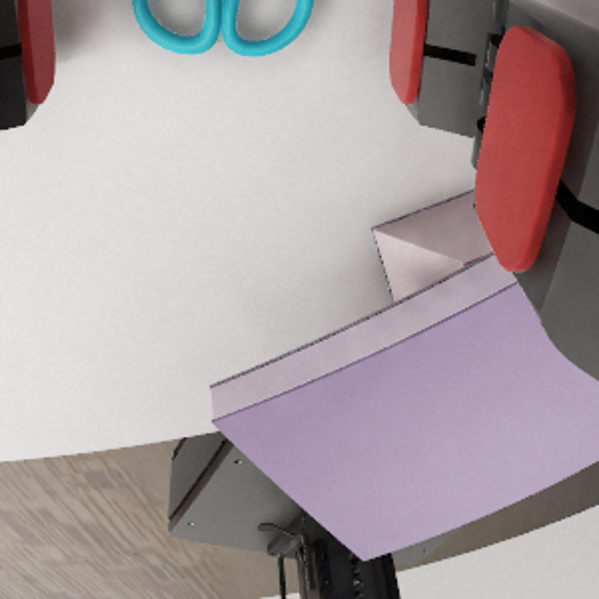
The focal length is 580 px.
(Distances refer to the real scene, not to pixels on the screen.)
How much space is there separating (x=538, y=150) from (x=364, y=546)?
0.221 meters

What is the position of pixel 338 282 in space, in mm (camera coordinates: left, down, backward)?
(-15, -6, -229)

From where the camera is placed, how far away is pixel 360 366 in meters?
0.172

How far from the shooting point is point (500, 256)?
0.087 meters

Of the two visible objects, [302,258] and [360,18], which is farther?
[302,258]

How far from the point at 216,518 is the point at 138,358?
74.9 centimetres

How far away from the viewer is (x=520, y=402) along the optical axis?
0.643 feet

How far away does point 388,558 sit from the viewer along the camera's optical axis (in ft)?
2.972

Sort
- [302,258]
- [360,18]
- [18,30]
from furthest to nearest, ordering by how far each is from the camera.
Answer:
[302,258] > [360,18] > [18,30]

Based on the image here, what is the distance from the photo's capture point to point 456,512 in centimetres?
24.1

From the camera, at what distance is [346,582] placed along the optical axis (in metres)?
0.876

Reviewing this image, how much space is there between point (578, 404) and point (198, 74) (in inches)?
7.09

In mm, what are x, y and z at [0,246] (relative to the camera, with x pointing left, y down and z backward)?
(113, -17, -201)

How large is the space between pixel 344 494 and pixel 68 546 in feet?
6.169

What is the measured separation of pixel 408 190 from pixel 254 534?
0.878 meters

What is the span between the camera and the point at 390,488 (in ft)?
0.719

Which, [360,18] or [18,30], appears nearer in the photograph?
[18,30]

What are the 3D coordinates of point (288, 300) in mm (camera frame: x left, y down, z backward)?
(4, 0, -231)

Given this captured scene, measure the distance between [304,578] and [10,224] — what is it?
35.41 inches

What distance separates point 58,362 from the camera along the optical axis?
241 mm

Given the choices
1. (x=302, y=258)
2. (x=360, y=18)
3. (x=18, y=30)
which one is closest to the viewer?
(x=18, y=30)

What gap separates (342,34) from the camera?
0.168 meters
